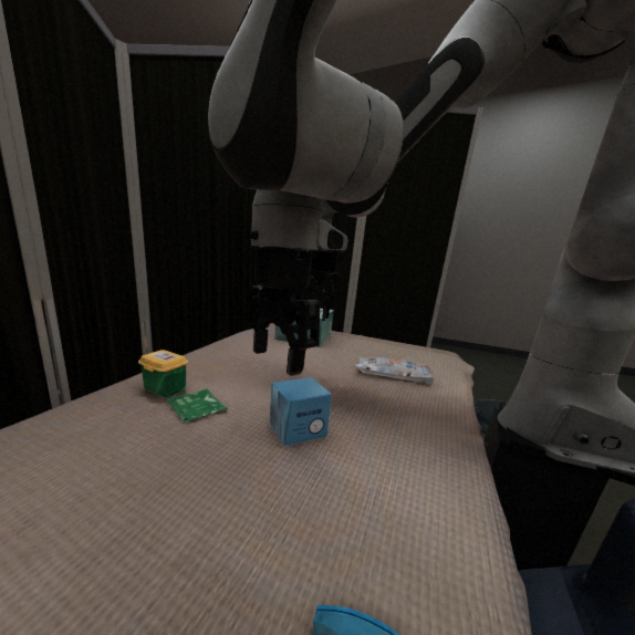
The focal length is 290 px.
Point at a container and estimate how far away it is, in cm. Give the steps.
Pixel: (168, 371)
Edges: (142, 378), (185, 368)
Apparent size = sqrt((185 - 142)^2 + (378 - 368)^2) = 44 px
Real size: about 9.1 cm
Distance from the camera = focal length * real size / apparent size = 290 * 9.1 / 44 = 60.0 cm
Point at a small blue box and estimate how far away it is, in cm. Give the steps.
Pixel: (304, 409)
Edges: (300, 378), (300, 442)
Apparent size = 442 - 378 = 64 px
Real size: about 10.6 cm
Distance from the camera = focal length * real size / apparent size = 290 * 10.6 / 64 = 48.0 cm
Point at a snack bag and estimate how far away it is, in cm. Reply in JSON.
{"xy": [404, 366], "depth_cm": 75.0}
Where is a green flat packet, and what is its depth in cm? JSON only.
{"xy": [191, 403], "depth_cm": 56.9}
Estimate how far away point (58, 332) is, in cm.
84.5
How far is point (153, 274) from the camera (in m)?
1.38
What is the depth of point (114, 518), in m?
0.34
